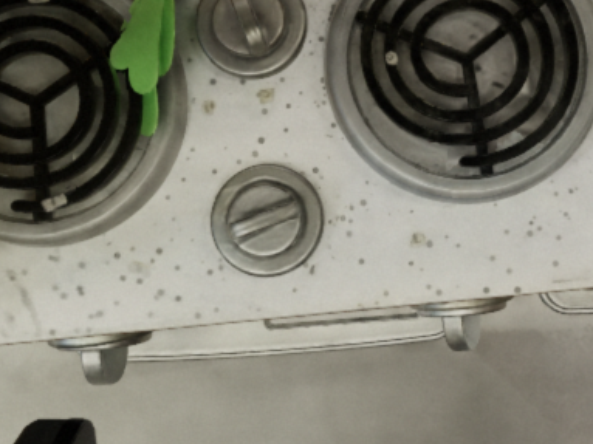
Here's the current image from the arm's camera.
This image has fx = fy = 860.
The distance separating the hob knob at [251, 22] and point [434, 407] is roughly 0.670 meters.
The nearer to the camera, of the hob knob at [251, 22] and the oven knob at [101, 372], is the hob knob.
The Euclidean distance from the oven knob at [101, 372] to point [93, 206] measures 0.096 meters.
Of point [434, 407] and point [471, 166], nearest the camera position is point [471, 166].
